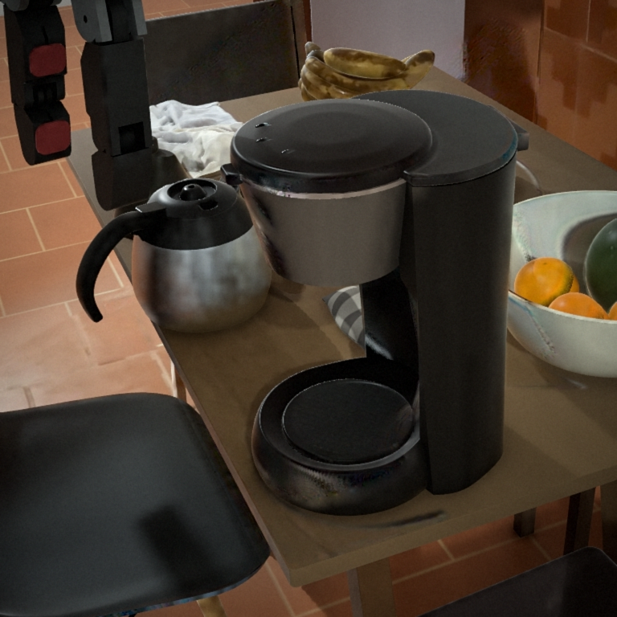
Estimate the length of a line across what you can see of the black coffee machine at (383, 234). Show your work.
Real span ≈ 31.1 cm
Edges: (368, 93), (413, 497)
Span in pixels = sqrt((413 - 368)^2 + (497 - 93)^2) = 406 px
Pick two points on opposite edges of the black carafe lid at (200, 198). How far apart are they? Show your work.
Real span ≈ 8.7 cm
Edges: (150, 198), (236, 198)
Span in pixels = 236 - 150 = 86 px
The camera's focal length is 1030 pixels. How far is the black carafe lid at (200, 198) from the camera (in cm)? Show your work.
Distance from the camera = focal length * real span / span in pixels = 1030 * 8.7 / 86 = 104.2 cm
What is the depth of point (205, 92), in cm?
173.7
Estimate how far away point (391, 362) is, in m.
0.89
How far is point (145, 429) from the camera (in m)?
1.34
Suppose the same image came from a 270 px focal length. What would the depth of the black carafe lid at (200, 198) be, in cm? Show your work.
Distance from the camera = focal length * real span / span in pixels = 270 * 8.7 / 86 = 27.3 cm
